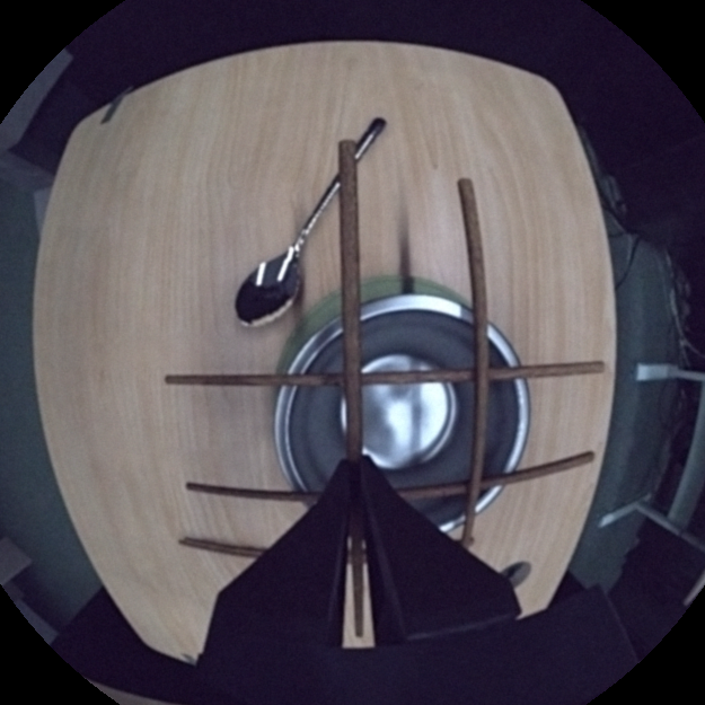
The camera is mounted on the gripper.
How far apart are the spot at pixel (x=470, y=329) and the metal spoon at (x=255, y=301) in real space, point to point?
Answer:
around 0.128 metres
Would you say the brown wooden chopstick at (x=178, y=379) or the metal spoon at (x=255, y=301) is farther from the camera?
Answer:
the metal spoon
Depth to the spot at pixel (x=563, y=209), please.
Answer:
around 0.182 metres
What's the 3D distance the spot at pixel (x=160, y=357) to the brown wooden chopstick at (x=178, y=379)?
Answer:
around 0.081 metres
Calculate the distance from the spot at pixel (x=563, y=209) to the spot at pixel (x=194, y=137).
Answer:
around 0.324 metres
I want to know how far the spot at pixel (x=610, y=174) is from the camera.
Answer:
around 0.791 metres
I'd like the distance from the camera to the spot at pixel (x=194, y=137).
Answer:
around 0.175 metres
